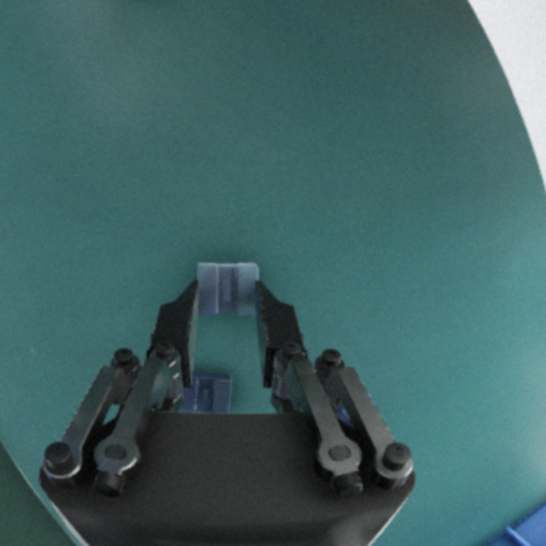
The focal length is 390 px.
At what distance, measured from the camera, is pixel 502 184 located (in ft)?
0.748

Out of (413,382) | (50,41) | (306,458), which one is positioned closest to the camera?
(306,458)

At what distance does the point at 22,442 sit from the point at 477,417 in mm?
320

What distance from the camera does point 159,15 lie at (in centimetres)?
18.4

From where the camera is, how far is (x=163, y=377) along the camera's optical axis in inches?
4.40

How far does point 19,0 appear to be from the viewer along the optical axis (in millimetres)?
168

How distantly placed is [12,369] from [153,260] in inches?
4.74

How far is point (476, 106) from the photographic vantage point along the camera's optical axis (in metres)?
0.218

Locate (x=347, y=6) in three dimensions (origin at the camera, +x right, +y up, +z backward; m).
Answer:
(0.050, 0.159, -0.197)

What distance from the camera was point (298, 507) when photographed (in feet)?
0.261

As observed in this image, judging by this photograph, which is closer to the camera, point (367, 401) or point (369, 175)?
point (367, 401)

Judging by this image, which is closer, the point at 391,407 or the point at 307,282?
the point at 307,282

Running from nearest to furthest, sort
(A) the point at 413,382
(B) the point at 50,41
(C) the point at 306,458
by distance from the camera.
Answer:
(C) the point at 306,458 → (B) the point at 50,41 → (A) the point at 413,382

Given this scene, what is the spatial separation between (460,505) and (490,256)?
0.687ft

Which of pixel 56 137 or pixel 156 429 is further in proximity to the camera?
pixel 56 137

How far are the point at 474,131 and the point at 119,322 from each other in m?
0.248

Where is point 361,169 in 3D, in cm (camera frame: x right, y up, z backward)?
(5.1, 5.7, -21.4)

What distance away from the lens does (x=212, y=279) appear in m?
0.181

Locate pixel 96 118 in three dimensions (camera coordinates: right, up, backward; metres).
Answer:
(-0.097, 0.085, -0.189)

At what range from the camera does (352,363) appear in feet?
0.758

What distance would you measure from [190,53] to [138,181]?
0.078m

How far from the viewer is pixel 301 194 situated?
21.1 cm

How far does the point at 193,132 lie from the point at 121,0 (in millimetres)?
98
